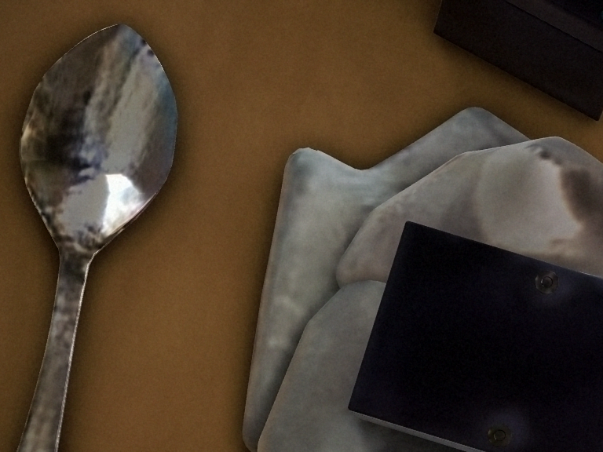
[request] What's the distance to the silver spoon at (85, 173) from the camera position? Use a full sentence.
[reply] The silver spoon at (85, 173) appears at a camera distance of 78.0 centimeters.
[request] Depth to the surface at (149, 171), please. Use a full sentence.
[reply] The camera is separated from the surface at (149, 171) by 77.8 centimeters.
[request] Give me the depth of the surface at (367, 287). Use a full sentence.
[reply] The surface at (367, 287) appears at a camera distance of 76.0 centimeters.
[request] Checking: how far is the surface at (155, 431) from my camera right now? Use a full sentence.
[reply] The camera sees the surface at (155, 431) at a depth of 75.9 centimeters.
